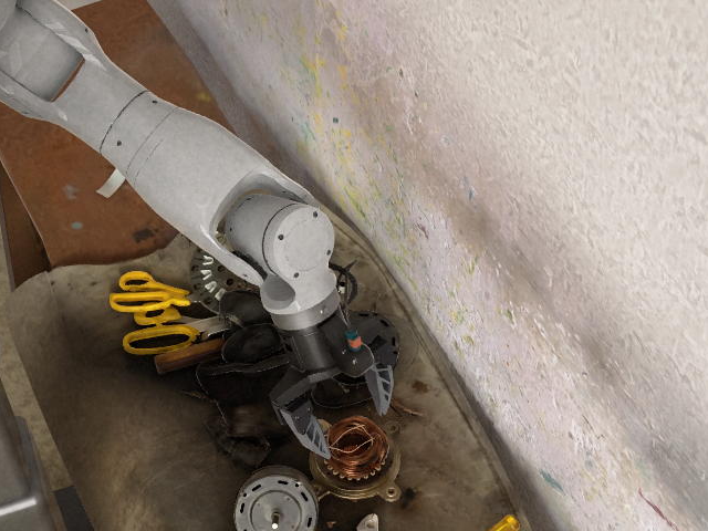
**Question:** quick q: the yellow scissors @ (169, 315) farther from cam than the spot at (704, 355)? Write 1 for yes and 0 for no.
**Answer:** 1

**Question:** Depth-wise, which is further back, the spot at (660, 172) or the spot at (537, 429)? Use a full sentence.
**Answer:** Depth comparison of the spot at (660, 172) and the spot at (537, 429): the farther is the spot at (537, 429).

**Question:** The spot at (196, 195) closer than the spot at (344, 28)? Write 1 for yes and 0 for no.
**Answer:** 1

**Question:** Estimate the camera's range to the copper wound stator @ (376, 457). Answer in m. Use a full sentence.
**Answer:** The distance from the camera to the copper wound stator @ (376, 457) comes out to 1.40 m.

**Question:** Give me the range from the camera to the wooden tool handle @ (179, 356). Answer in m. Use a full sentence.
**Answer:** In this image, the depth of the wooden tool handle @ (179, 356) is roughly 1.56 m.

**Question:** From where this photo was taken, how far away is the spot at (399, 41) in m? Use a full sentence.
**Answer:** From the lens, the spot at (399, 41) is about 1.37 m away.

